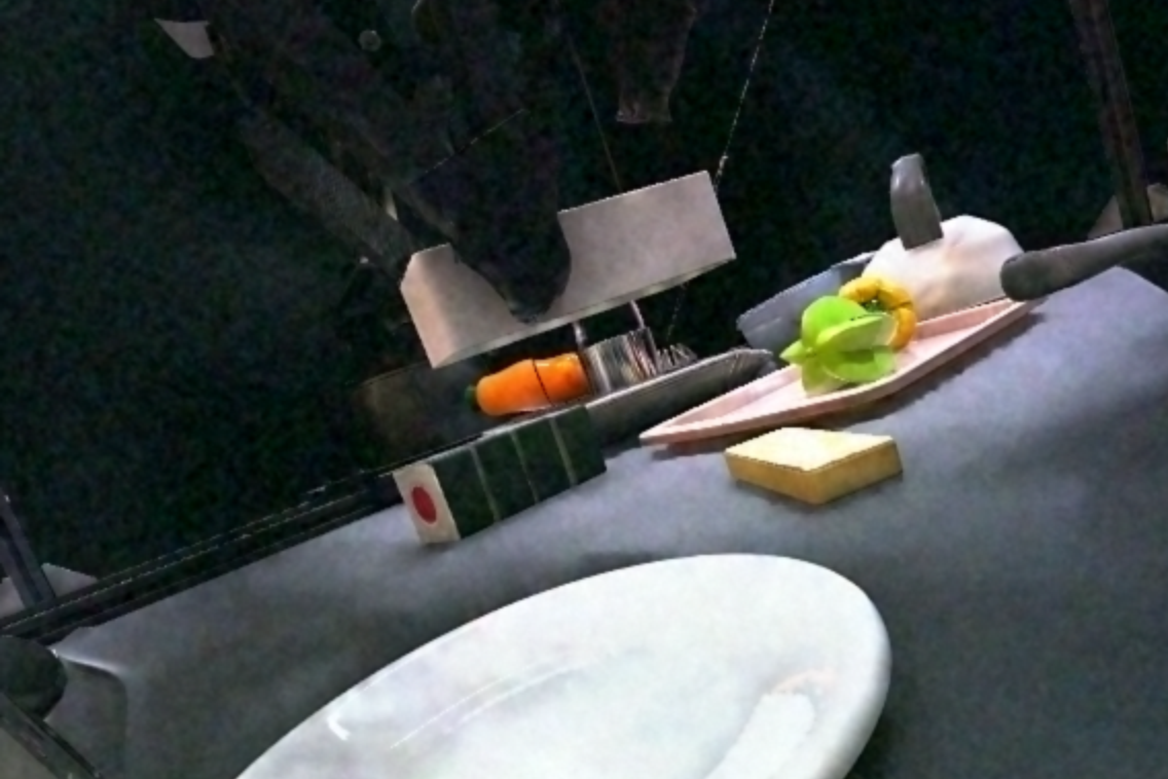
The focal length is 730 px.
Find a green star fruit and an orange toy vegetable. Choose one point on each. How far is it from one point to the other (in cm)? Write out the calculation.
Green star fruit: pixel (827, 368), depth ~ 33.9 cm
Orange toy vegetable: pixel (525, 393), depth ~ 54.2 cm
Difference across the image ~ 17.7 cm
Depth difference = 54.2 - 33.9 = 20.3 cm
Distance = sqrt(difference across the image**2 + depth difference**2) = sqrt(17.7**2 + 20.3**2) = 26.9 cm
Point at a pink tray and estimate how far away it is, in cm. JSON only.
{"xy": [763, 412], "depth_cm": 31.6}
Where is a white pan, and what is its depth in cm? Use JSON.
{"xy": [1150, 251], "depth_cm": 16.6}
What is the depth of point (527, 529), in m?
0.297
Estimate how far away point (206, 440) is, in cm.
69.8
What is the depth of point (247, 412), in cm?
73.2
